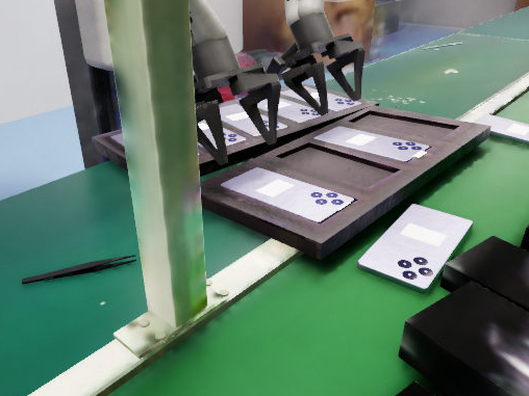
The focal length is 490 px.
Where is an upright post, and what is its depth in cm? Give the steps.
Pixel: (161, 220)
Opposite edges: (123, 141), (196, 136)
Span in pixels = √((196 − 123)² + (141 − 136)²) = 73 px
Actual span ≈ 5.4 cm
Depth = focal length × actual span / span in pixels = 490 × 5.4 / 73 = 36.2 cm
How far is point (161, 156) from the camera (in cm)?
34.4
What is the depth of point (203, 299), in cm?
44.1
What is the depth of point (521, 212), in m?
0.613
